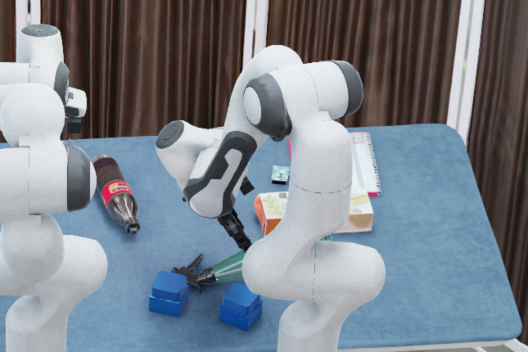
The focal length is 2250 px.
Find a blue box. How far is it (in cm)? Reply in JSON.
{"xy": [239, 300], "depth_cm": 444.2}
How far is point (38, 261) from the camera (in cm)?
378.1
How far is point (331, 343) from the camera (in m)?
4.11
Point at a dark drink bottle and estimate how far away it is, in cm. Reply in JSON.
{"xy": [106, 170], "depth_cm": 477.7}
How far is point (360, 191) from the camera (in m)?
4.77
